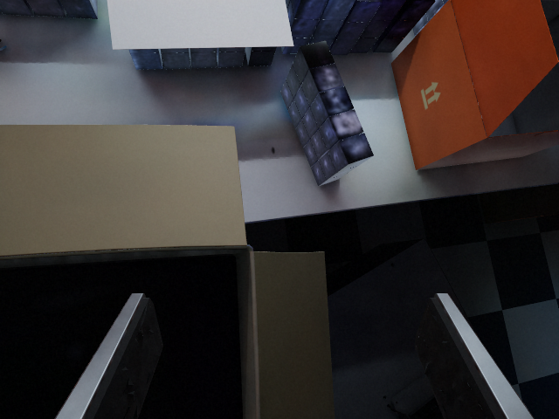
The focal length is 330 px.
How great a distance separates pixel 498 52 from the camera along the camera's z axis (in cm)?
42.7

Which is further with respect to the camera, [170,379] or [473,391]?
[170,379]

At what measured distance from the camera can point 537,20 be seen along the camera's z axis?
0.364 metres

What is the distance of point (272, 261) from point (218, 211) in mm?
78

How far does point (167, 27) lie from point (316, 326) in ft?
1.436

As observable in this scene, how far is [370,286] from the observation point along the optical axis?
98.3 centimetres

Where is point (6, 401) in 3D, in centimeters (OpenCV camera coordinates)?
(-34.1, 23.9, 40.9)

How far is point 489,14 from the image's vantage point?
43.1cm

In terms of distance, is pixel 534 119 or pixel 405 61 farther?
pixel 534 119

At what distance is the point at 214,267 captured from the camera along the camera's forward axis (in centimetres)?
47.3

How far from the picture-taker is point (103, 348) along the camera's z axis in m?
0.086

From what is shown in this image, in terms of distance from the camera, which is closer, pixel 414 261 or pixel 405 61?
pixel 405 61

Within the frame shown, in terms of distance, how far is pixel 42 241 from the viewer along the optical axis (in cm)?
29.2

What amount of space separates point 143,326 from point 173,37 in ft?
1.434

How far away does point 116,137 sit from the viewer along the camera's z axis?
0.368 metres

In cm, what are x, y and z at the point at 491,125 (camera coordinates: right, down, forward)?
(29.8, -11.9, 46.1)

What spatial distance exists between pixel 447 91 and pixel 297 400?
505 mm
